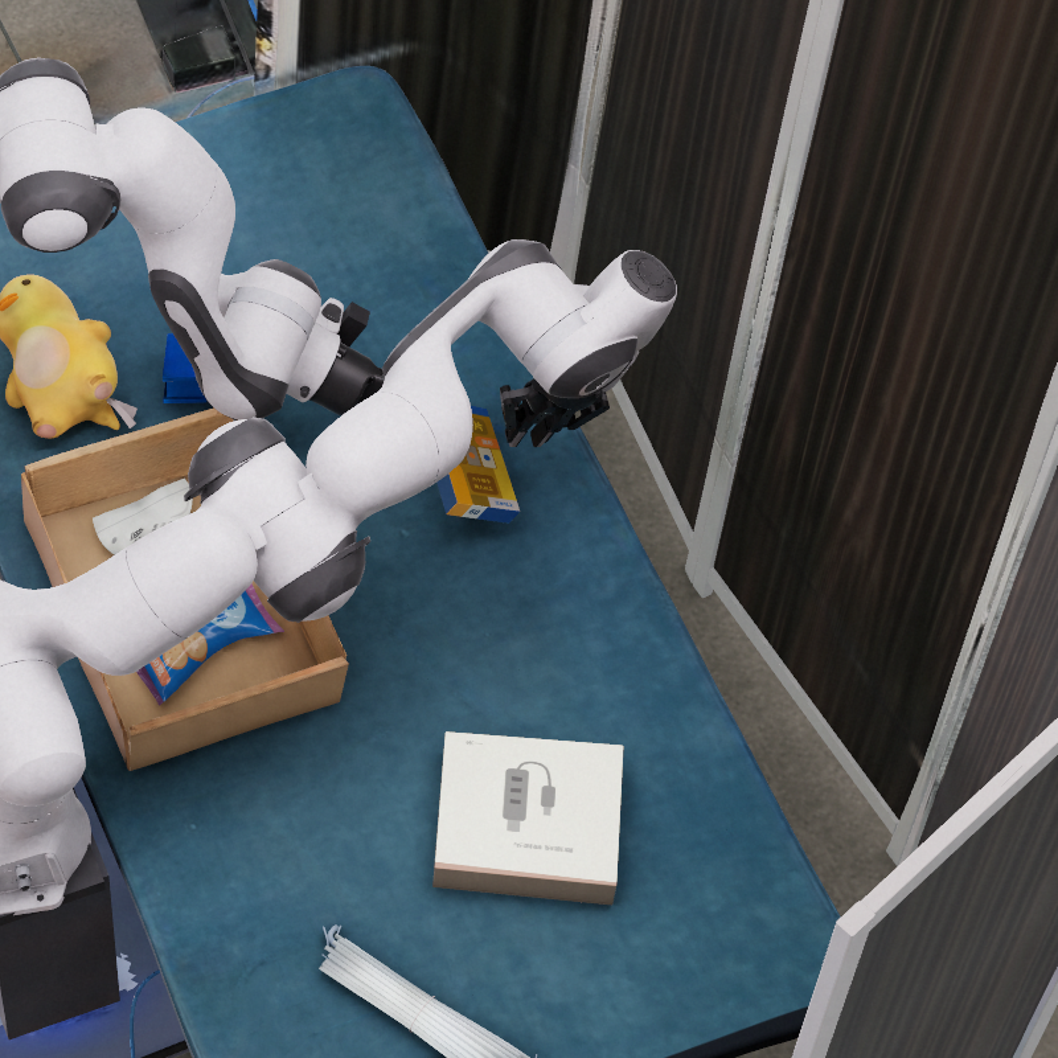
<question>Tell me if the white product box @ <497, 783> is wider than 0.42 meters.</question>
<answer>no</answer>
